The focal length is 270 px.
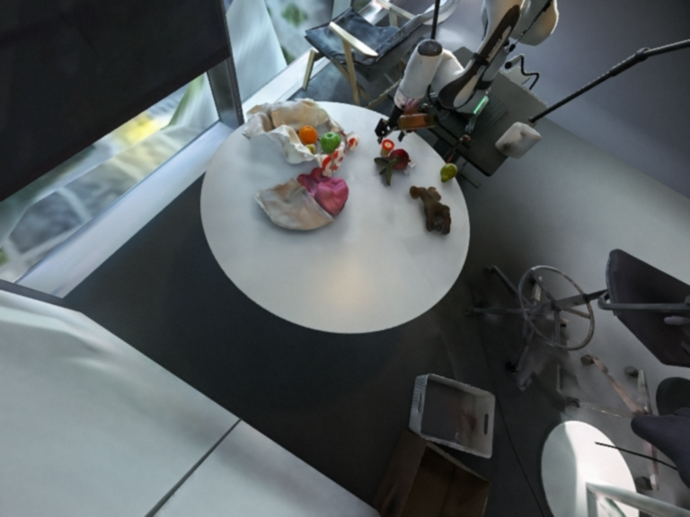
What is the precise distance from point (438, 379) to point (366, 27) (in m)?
2.668

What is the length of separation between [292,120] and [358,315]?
0.769 m

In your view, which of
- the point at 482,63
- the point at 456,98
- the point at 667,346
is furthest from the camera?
the point at 667,346

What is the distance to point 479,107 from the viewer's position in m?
1.227

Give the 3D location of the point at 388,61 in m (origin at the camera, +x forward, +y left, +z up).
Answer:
(1.867, -0.304, 1.377)

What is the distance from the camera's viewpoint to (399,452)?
1.332 m

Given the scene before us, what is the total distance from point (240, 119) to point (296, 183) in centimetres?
133.9

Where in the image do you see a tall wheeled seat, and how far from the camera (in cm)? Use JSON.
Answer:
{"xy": [648, 297], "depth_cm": 121.0}

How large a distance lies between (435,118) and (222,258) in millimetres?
838

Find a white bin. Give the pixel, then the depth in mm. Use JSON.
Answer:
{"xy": [447, 417], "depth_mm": 1497}

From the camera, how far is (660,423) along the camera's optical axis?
3.643 feet

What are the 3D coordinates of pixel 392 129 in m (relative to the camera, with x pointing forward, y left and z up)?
(0.980, -0.173, 0.473)

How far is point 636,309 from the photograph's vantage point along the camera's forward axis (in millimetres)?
1039

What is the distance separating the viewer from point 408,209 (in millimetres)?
1044

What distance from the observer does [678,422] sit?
3.554 ft

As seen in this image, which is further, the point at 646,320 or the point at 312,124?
the point at 646,320

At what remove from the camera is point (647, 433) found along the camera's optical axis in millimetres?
1118

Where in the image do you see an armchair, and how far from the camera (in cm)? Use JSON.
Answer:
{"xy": [349, 27], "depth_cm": 215.1}

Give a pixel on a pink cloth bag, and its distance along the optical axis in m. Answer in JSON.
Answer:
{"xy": [337, 191], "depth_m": 0.915}

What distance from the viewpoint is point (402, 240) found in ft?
3.228

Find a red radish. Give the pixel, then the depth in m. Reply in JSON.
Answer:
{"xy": [394, 157], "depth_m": 1.060}

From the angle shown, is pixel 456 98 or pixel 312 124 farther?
pixel 312 124
